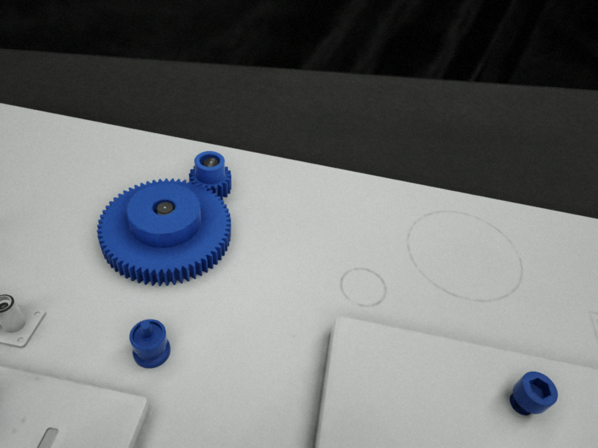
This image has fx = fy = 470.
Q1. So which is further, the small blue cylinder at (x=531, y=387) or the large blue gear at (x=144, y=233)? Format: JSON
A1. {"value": "large blue gear"}

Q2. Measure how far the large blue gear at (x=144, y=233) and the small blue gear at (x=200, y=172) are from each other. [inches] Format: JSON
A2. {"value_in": 1.9}

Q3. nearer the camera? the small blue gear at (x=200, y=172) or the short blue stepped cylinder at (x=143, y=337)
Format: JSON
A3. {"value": "short blue stepped cylinder"}

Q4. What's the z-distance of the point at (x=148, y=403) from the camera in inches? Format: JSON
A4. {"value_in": 6.9}

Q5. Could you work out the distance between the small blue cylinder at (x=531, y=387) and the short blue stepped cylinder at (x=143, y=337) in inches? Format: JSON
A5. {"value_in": 5.8}

